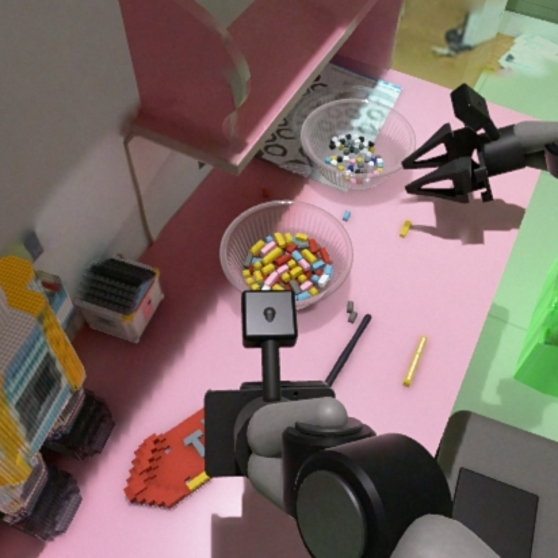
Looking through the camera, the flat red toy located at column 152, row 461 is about 0.651 meters away.
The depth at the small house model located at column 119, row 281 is 0.704 meters.
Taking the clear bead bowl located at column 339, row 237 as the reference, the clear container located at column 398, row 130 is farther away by 0.121 meters.
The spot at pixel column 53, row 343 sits 0.502 meters from the camera.
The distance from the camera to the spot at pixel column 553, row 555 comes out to 1.125 meters.
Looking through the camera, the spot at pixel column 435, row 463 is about 0.318 meters away.
